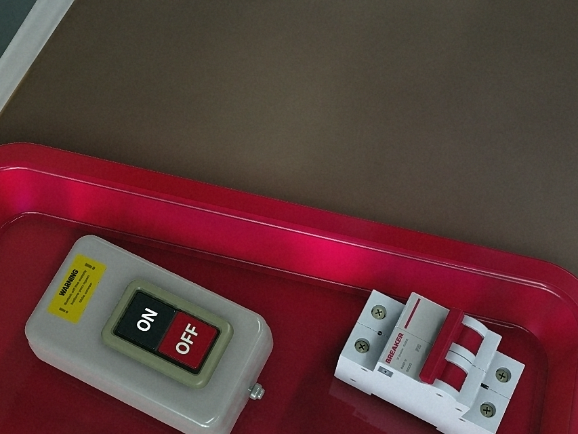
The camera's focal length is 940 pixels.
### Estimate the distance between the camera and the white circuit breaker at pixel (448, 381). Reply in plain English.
Roughly 15.7 in.

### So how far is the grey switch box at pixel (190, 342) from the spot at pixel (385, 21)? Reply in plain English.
9.4 in or so.

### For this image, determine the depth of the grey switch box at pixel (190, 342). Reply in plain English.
Looks like 16.4 in.

